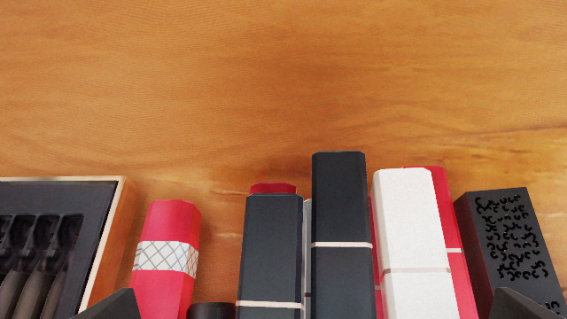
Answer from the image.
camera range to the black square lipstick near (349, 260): 121 mm
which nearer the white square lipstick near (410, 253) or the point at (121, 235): the white square lipstick near (410, 253)
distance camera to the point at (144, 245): 149 mm
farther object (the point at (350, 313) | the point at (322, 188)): the point at (322, 188)
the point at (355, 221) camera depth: 127 mm
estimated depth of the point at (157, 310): 137 mm
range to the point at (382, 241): 125 mm
